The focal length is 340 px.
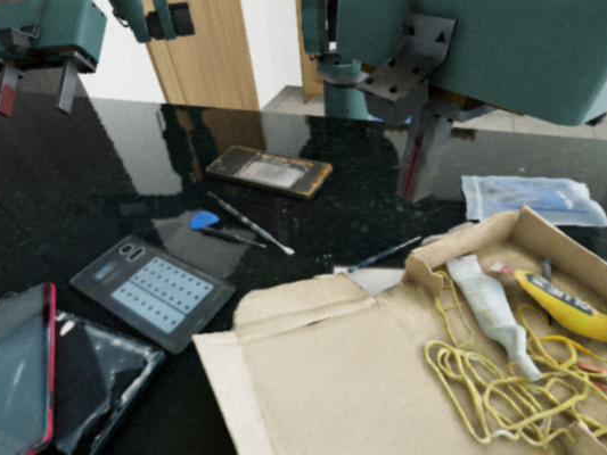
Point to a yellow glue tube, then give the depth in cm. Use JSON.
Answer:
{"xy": [583, 323], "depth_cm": 24.0}

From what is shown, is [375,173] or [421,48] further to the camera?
[375,173]

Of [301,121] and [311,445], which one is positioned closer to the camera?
[311,445]

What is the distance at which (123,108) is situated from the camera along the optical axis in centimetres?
66.7

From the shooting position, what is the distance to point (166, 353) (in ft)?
0.89

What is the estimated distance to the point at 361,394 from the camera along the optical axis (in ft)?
0.70

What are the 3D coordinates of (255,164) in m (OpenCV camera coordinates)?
(-0.064, -0.085, 0.456)

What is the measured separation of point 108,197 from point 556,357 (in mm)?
490

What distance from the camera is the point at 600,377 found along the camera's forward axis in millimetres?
224

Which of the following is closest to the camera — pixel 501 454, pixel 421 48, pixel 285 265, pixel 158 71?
pixel 421 48

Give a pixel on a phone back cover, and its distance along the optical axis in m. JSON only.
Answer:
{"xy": [173, 289], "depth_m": 0.316}

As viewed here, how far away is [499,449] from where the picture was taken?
20.1cm

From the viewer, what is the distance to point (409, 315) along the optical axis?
27.1 centimetres

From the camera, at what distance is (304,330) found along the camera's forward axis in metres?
0.25

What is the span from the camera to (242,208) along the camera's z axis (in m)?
0.40

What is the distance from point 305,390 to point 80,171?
476 millimetres

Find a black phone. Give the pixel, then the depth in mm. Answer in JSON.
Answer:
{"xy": [99, 389], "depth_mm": 243}

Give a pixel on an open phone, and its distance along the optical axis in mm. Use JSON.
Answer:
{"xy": [310, 182], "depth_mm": 414}

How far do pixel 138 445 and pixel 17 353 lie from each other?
0.13 metres

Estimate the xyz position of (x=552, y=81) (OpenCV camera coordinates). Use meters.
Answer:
(0.099, -0.058, 0.139)

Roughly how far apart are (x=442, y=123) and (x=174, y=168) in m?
0.38
